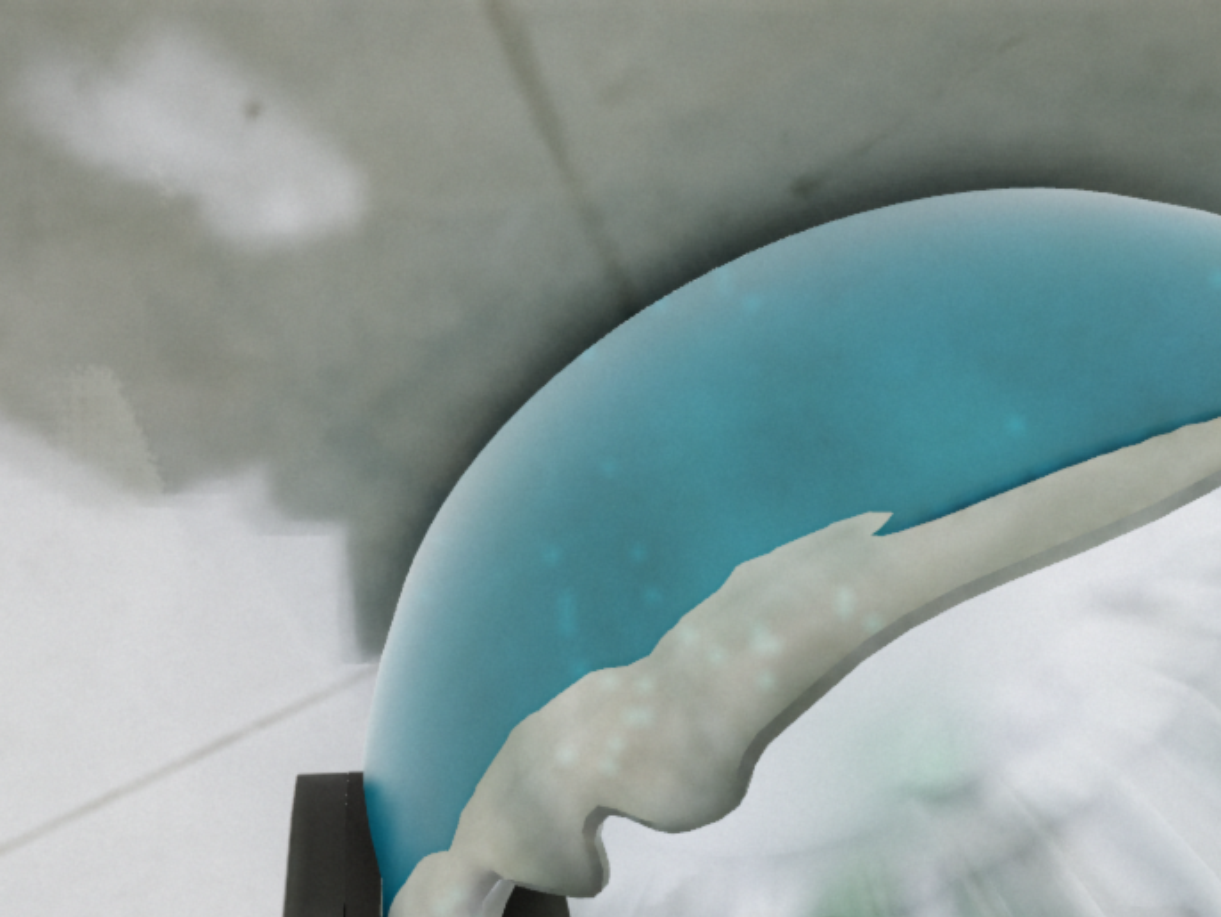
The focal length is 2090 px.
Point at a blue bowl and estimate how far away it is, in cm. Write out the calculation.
Location: (549, 554)
Edges: (370, 711), (1196, 208)
Span in pixels = sqrt((1196 - 370)**2 + (711 - 208)**2) = 967 px
True span ~ 7.2 cm
Distance from the camera = focal length * true span / span in pixels = 2090 * 7.2 / 967 = 15.6 cm
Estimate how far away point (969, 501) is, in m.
0.127
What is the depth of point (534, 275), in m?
0.171
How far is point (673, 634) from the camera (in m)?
0.134
